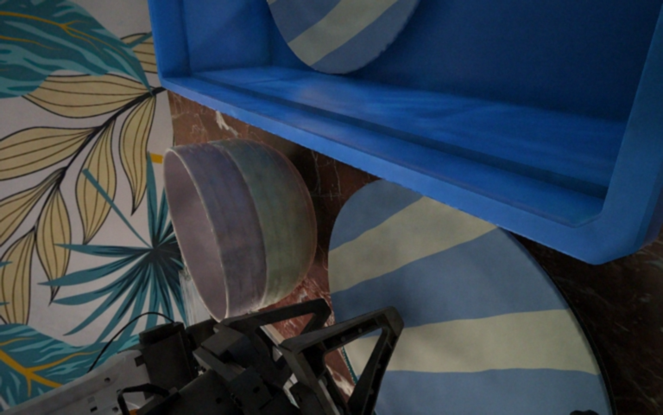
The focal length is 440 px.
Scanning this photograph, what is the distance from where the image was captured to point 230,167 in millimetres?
331

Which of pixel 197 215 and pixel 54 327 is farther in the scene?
pixel 54 327

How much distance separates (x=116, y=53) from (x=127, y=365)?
1.635 feet

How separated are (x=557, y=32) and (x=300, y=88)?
0.470 feet

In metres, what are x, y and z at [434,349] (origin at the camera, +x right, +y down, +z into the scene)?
(0.061, 0.083, 0.256)

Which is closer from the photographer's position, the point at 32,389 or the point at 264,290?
the point at 264,290

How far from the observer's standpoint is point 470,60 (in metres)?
0.22

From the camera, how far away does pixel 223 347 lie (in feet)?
0.86

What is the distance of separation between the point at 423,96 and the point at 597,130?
92 mm

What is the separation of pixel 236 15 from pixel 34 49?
1.540 ft

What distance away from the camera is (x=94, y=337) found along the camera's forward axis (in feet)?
2.75

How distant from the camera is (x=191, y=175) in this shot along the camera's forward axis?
315 mm

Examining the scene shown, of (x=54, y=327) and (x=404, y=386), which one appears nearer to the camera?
(x=404, y=386)

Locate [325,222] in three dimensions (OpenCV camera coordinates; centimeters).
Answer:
(-0.5, 1.3, 38.5)

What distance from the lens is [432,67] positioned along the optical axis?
0.24m

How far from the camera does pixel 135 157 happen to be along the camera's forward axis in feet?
2.57

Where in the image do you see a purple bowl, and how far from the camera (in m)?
(230, 240), 0.309 m

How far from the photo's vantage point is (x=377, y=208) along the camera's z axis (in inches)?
10.32

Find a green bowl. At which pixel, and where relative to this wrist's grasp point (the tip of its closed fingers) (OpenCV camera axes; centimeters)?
[287, 264], offset (-4.0, -0.6, 24.8)
